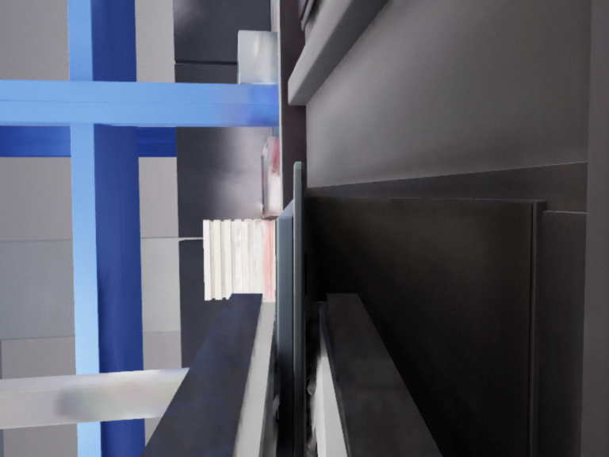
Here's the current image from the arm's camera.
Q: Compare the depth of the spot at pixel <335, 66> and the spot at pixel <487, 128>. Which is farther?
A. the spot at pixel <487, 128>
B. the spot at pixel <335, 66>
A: B.
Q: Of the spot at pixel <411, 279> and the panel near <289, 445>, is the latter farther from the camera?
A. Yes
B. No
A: B.
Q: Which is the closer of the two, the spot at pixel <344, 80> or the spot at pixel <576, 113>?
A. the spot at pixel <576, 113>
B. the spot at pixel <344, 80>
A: A.
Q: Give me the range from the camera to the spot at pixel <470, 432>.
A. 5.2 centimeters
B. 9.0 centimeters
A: B.
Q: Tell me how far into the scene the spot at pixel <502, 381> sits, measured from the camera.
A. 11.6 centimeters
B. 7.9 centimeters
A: B.
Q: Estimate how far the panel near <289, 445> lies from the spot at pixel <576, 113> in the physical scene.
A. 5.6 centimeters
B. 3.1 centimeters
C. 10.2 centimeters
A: A.
